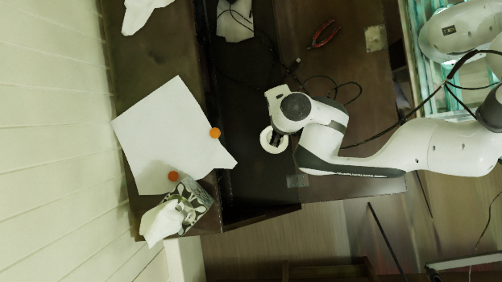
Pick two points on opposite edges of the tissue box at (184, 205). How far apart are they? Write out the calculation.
True size ≈ 10.6 cm
Endpoints: (170, 191), (198, 219)
Size in the image = √((198 - 170)² + (219 - 191)²) = 40 px
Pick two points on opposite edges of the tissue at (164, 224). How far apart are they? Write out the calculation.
True size ≈ 8.3 cm
Endpoints: (154, 208), (170, 234)
Size in the image = √((170 - 154)² + (234 - 208)²) = 31 px
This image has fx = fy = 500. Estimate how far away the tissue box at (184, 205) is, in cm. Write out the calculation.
Distance = focal length · true size / size in the image = 500 · 10.6 / 40 = 132.5 cm
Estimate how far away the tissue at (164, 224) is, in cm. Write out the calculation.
Distance = focal length · true size / size in the image = 500 · 8.3 / 31 = 133.9 cm
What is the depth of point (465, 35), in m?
1.165
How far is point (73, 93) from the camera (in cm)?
128.4
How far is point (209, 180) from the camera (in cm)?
146.6
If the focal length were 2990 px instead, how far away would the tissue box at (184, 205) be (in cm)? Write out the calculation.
Distance = focal length · true size / size in the image = 2990 · 10.6 / 40 = 792.4 cm
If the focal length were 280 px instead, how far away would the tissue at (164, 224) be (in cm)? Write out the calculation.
Distance = focal length · true size / size in the image = 280 · 8.3 / 31 = 75.0 cm
